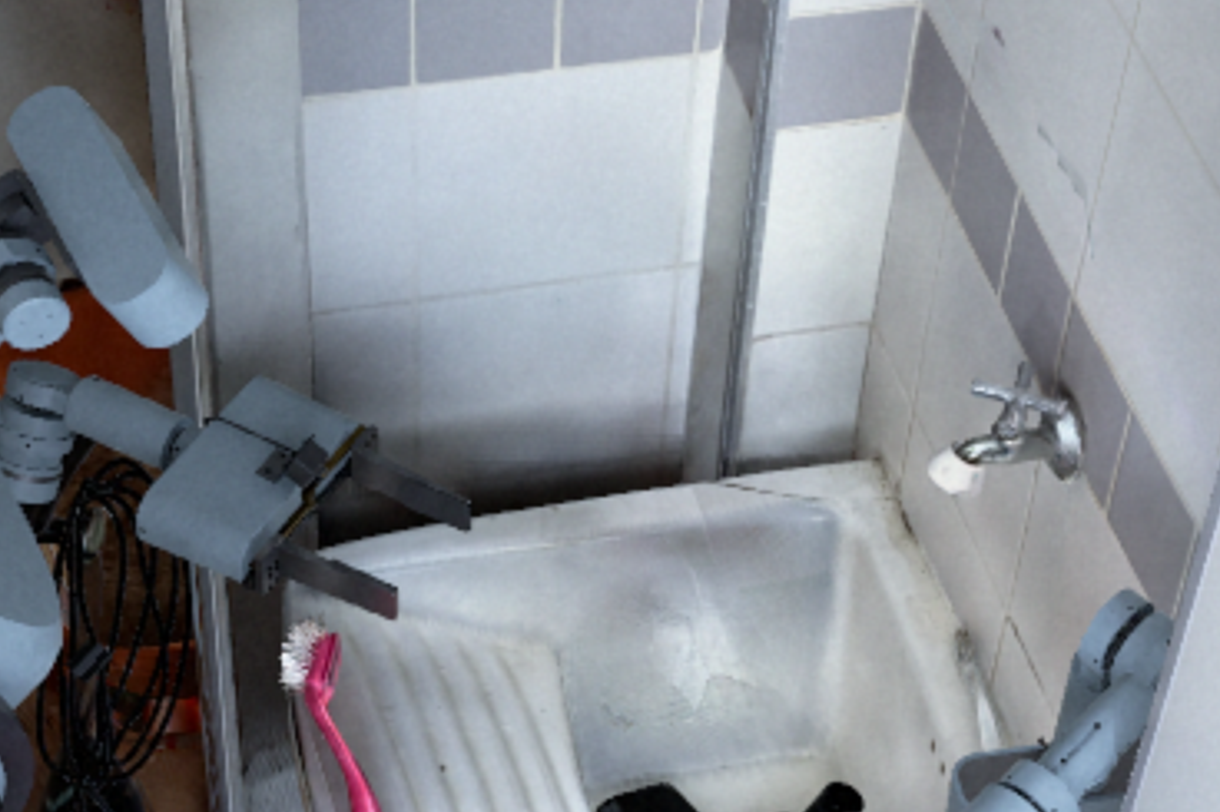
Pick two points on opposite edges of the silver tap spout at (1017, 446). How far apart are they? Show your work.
Actual size ≈ 10.3 cm
Endpoints: (928, 459), (1083, 438)
Size in pixels = sqrt((1083 - 928)^2 + (459 - 438)^2) = 156 px
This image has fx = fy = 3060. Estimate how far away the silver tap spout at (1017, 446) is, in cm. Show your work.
Depth = focal length * actual size / size in pixels = 3060 * 10.3 / 156 = 202.0 cm
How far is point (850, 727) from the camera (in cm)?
249.2
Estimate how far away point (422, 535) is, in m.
2.305
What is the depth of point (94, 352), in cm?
328.1
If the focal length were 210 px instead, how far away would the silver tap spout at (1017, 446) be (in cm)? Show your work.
Depth = focal length * actual size / size in pixels = 210 * 10.3 / 156 = 13.9 cm
